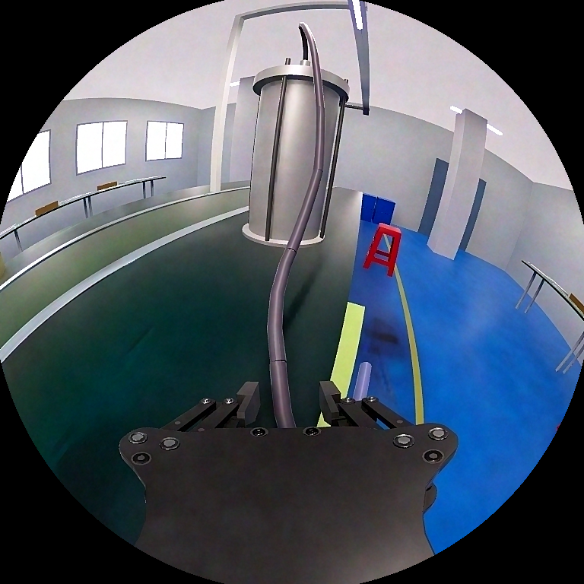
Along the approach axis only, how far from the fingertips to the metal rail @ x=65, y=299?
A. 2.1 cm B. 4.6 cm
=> B.
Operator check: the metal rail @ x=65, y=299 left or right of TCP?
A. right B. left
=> B.
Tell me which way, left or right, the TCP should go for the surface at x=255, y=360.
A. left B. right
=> A.
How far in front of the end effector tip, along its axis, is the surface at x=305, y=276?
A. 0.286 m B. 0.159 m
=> B.
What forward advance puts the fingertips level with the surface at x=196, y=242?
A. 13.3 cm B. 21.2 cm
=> B.
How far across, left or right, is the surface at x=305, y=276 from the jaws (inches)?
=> Right 0.7 in.
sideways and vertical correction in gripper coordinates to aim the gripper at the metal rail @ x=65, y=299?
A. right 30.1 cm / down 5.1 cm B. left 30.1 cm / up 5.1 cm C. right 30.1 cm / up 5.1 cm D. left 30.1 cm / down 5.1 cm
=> B.
